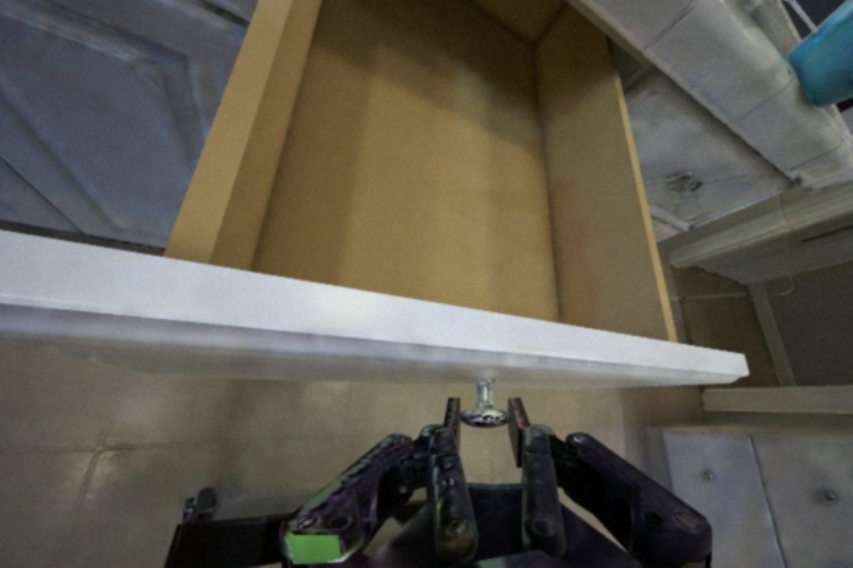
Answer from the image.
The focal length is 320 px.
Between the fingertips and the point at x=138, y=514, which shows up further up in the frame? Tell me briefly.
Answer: The fingertips are further up in the frame.
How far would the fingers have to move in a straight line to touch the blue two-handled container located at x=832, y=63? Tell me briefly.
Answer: 44.4 cm from the fingertips.
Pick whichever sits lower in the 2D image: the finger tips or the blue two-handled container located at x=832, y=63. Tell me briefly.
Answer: In the 2D image, the finger tips appear lower than the blue two-handled container located at x=832, y=63.
